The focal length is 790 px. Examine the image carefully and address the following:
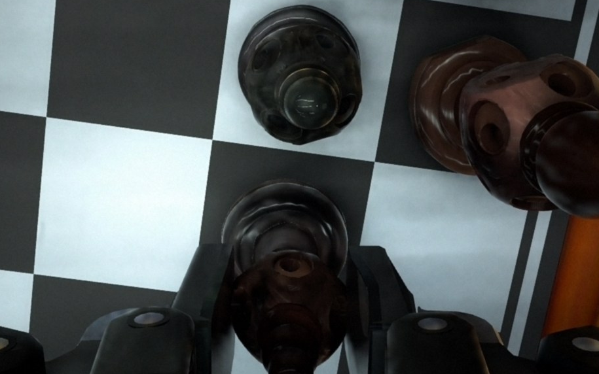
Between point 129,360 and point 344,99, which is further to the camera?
point 344,99

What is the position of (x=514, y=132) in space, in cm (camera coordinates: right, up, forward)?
(3.5, 0.9, 12.9)

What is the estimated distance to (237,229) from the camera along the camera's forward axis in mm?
172

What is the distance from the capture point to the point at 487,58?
6.92 inches

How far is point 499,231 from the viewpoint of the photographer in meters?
0.197

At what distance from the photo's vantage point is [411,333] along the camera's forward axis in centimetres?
10.1

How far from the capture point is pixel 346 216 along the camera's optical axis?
0.194 metres

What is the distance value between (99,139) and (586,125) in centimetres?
11.5

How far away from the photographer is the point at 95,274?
0.641ft

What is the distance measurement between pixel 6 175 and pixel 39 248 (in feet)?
0.064

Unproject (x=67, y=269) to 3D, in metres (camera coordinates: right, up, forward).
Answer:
(-0.057, -0.020, 0.195)

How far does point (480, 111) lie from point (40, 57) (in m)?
0.103

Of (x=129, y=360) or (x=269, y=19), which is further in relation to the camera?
(x=269, y=19)

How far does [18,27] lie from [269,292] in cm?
9.3

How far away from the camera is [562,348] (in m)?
0.097

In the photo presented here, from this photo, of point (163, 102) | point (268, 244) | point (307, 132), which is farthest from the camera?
point (163, 102)

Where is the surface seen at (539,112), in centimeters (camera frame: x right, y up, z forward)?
(3.8, 1.2, 12.6)

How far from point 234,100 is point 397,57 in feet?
0.129

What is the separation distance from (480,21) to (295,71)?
75 millimetres

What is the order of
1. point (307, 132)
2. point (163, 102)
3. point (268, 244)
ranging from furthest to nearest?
point (163, 102), point (268, 244), point (307, 132)

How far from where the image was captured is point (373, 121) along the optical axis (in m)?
0.189

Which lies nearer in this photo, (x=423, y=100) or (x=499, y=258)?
(x=423, y=100)

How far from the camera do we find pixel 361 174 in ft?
0.630
